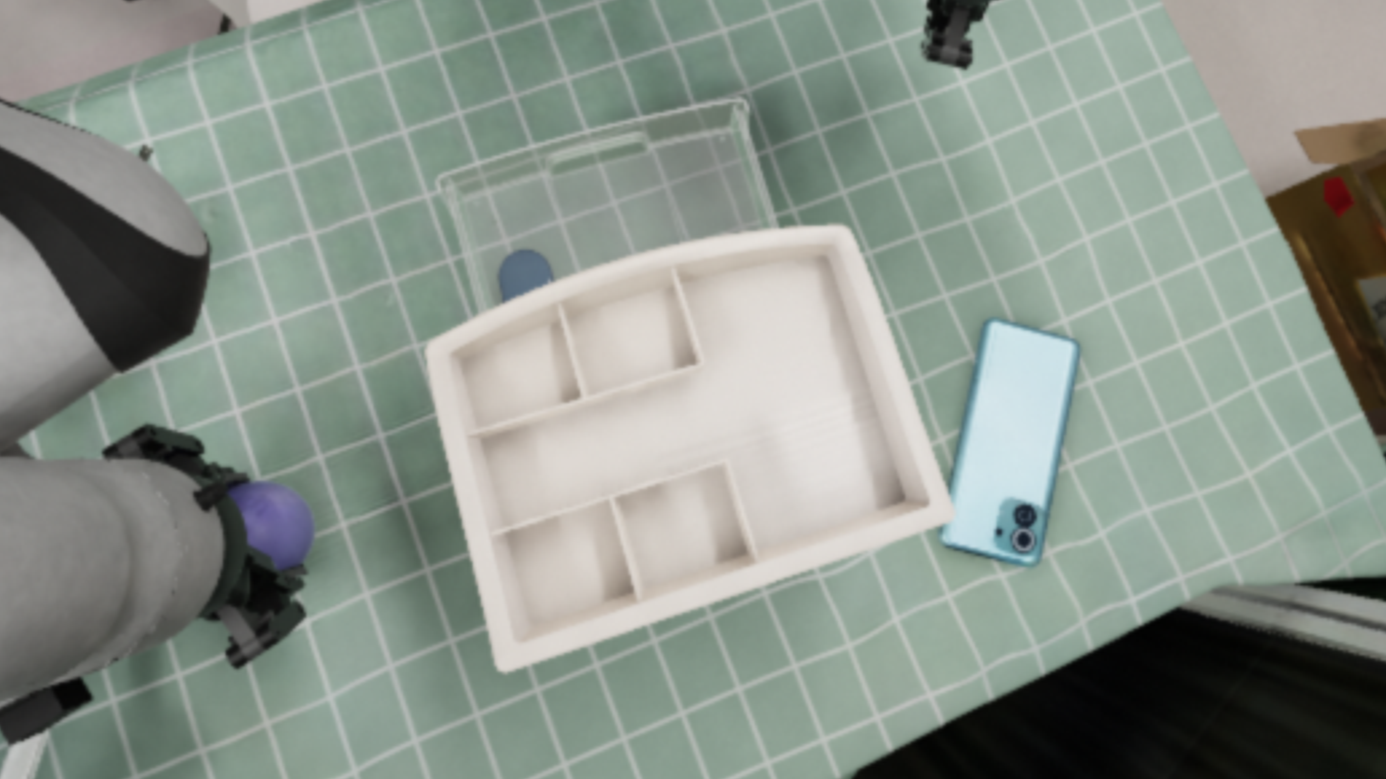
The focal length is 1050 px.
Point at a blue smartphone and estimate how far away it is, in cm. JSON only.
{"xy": [1027, 374], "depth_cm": 73.9}
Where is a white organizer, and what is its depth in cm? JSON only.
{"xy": [742, 366], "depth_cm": 53.3}
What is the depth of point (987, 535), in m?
0.715
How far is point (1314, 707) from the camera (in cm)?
67.7
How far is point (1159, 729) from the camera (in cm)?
81.1
